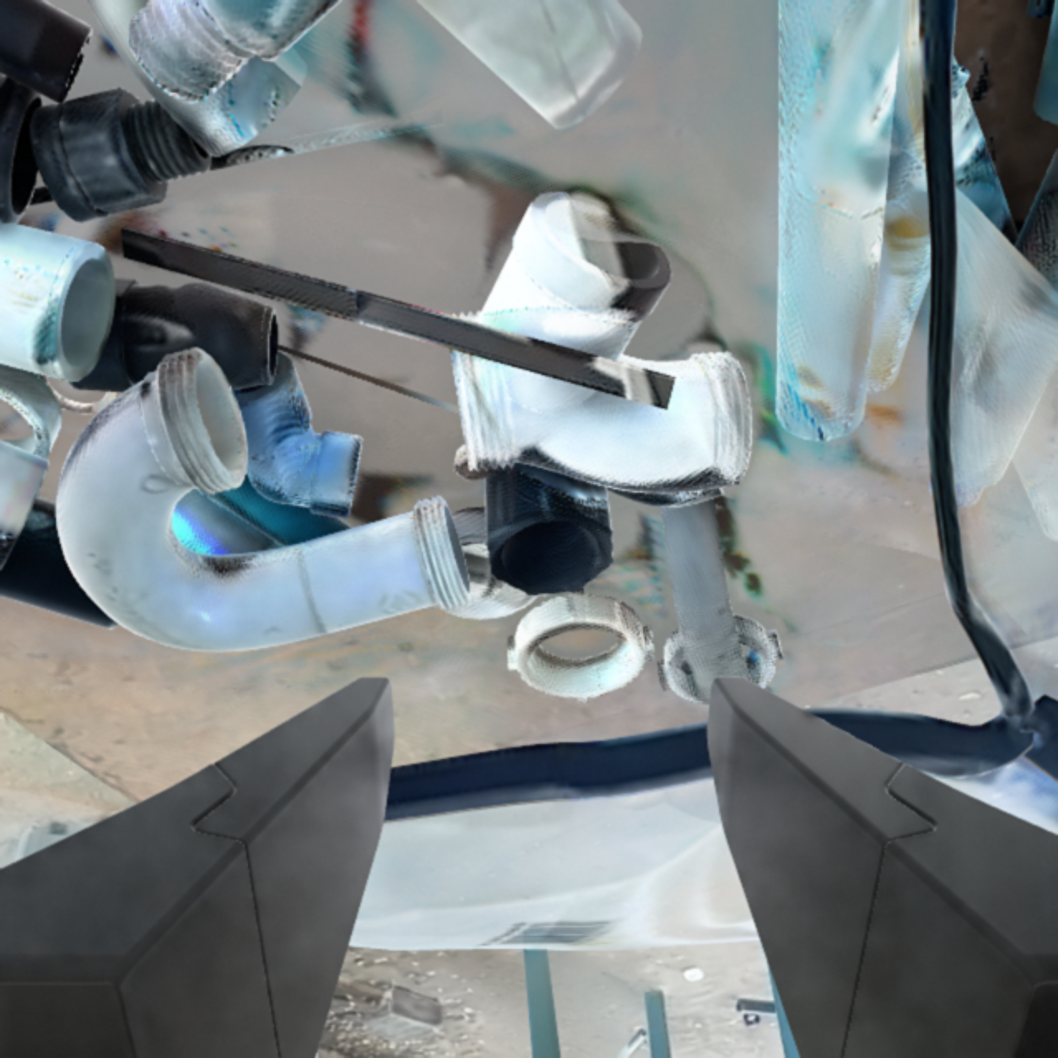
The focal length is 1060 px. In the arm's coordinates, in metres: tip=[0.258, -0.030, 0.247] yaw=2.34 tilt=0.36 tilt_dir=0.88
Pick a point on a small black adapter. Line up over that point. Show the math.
Small black adapter: at (75, 147)
Going straight down, the gripper lands at: (514, 142)
Error right in the image ≈ -0.107 m
Error up in the image ≈ -0.007 m
Image right, in the arm's axes = (cos(yaw), sin(yaw)) = (cos(2.34), sin(2.34)) = (-0.696, 0.718)
Image up, in the arm's axes = (-sin(yaw), cos(yaw)) = (-0.718, -0.696)
Move = error right × image right + error up × image up = -0.107 × (-0.696, 0.718) + (-0.007) × (-0.718, -0.696) = (0.079, -0.072) m
Target = tip + move = (0.258, -0.030) + (0.079, -0.072) = (0.337, -0.102) m
Length of the move = √(0.079² + (-0.072)²) = 0.107 m
Lined up to begin with (within 0.02 m)? 0.107 ≥ 0.02, so no
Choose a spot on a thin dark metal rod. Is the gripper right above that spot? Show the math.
Thin dark metal rod: at (359, 309)
Going straight down, the gripper lands at: (514, 142)
Error right in the image ≈ -0.044 m
Error up in the image ≈ -0.057 m
Image right, in the arm's axes = (cos(yaw), sin(yaw)) = (cos(2.34), sin(2.34)) = (-0.696, 0.718)
Image up, in the arm's axes = (-sin(yaw), cos(yaw)) = (-0.718, -0.696)
Move = error right × image right + error up × image up = -0.044 × (-0.696, 0.718) + (-0.057) × (-0.718, -0.696) = (0.072, 0.008) m
Target = tip + move = (0.258, -0.030) + (0.072, 0.008) = (0.330, -0.022) m
Length of the move = √(0.072² + 0.008²) = 0.072 m
Lined up (within 0.02 m)? 0.072 ≥ 0.02, so no
